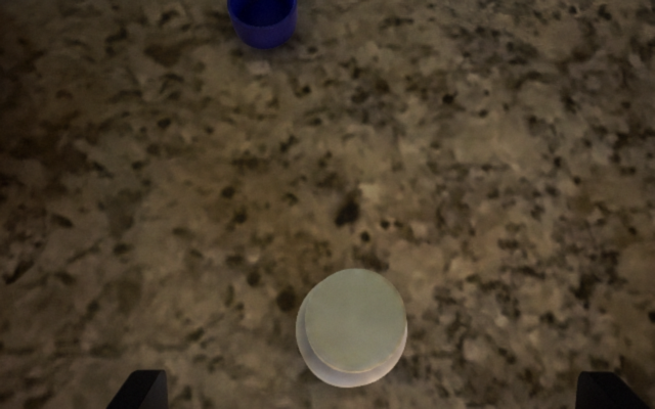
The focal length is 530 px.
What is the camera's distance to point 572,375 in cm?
18.8

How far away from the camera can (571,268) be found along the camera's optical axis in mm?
201

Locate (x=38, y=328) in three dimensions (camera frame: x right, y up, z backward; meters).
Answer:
(-0.106, -0.045, -0.194)

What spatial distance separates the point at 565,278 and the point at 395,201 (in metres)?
0.070

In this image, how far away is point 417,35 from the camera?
0.237m

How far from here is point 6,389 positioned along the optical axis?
187 millimetres

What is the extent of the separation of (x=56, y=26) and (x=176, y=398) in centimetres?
17.2

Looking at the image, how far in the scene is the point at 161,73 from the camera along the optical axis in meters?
0.230

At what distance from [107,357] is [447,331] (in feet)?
0.404

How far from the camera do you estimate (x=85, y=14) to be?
9.47 inches

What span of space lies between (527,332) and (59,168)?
193mm

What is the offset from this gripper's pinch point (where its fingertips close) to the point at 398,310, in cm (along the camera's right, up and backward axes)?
(0.9, 1.4, -1.2)

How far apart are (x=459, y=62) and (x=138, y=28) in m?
0.144

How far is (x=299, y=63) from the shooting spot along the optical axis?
23.2 cm

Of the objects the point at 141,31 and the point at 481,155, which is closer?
the point at 481,155

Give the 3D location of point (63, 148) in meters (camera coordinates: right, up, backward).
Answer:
(-0.108, 0.023, -0.218)

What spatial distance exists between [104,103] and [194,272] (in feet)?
0.280

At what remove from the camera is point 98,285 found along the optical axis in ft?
0.652

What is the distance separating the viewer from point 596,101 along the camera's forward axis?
226mm

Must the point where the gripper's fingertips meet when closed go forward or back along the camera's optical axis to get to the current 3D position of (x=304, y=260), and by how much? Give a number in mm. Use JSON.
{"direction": "forward", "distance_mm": 76}

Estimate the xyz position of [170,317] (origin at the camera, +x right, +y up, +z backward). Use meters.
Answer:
(-0.058, -0.042, -0.195)

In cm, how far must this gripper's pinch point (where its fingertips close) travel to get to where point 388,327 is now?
1.6

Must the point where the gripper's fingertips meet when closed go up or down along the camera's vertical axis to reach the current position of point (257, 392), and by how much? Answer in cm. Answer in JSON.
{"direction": "down", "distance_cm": 2.4}

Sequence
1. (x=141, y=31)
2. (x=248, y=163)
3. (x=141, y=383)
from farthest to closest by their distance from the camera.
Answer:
(x=141, y=31) > (x=248, y=163) > (x=141, y=383)

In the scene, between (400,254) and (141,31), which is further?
(141,31)

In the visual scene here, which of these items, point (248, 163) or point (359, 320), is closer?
point (359, 320)

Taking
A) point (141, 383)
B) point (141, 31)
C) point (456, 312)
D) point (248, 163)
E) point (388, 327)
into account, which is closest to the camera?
point (141, 383)
